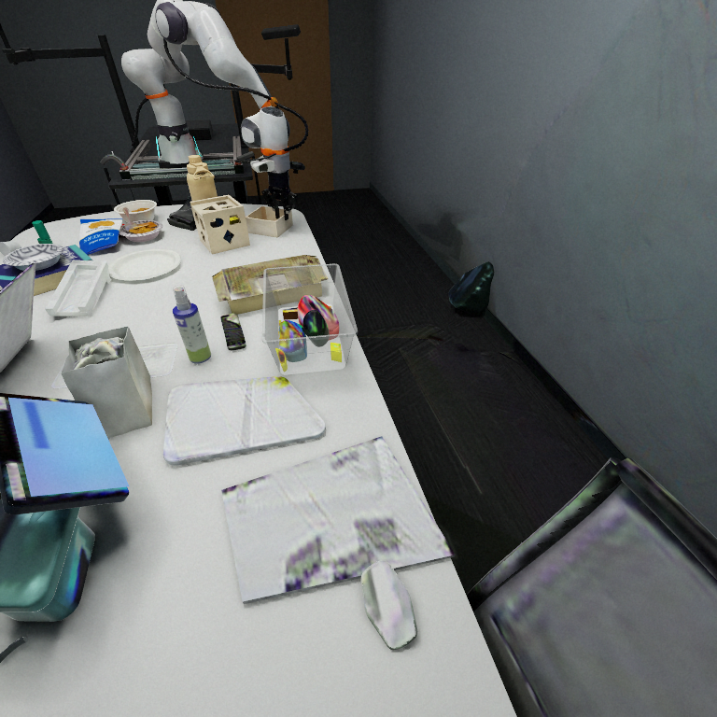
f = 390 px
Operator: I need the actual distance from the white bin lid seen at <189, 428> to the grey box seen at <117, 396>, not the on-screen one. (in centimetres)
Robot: 14.3 cm
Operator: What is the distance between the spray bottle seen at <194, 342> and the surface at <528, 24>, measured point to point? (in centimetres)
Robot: 193.7 cm
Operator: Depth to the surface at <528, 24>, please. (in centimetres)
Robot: 167.9 cm
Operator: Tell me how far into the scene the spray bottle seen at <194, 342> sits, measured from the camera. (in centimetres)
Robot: 88.3 cm
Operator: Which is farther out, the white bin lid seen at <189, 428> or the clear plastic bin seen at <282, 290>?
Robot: The clear plastic bin
